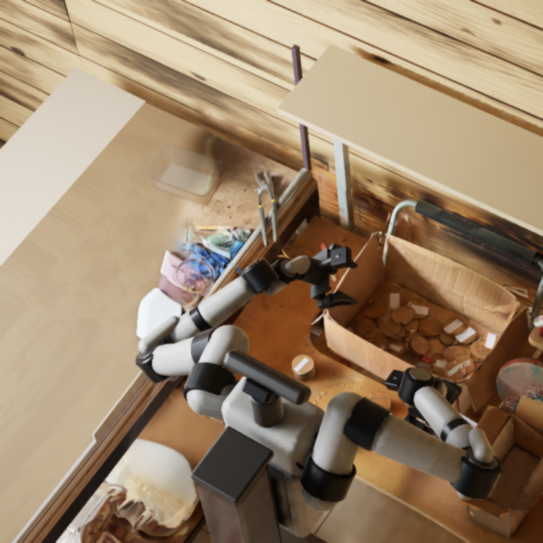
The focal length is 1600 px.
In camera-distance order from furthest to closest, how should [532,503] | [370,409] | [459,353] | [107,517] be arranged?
1. [107,517]
2. [459,353]
3. [532,503]
4. [370,409]

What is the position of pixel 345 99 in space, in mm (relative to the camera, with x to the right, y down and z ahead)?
(157, -366, 3401)

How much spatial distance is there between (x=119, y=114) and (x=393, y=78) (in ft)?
2.97

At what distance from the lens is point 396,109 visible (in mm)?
3373

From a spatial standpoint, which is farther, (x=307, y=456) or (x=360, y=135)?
(x=360, y=135)

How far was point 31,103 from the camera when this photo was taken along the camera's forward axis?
15.292 ft

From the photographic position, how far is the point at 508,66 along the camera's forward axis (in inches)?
127.55

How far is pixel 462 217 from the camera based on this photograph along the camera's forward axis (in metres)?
3.76

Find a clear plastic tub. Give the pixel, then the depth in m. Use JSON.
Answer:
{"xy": [201, 180], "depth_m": 3.911}

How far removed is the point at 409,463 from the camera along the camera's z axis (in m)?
2.99

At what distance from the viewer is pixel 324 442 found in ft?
9.96

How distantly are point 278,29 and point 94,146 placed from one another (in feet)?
2.10

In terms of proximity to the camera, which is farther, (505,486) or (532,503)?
(505,486)

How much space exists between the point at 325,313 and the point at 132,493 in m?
0.79

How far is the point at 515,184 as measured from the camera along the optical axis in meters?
3.24

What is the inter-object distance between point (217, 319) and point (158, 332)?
0.13 meters

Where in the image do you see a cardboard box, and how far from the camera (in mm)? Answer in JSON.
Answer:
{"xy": [459, 285], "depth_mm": 3720}

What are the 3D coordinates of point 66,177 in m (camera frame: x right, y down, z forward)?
(-0.506, -0.232, 3.955)

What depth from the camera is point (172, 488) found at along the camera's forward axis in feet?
13.34
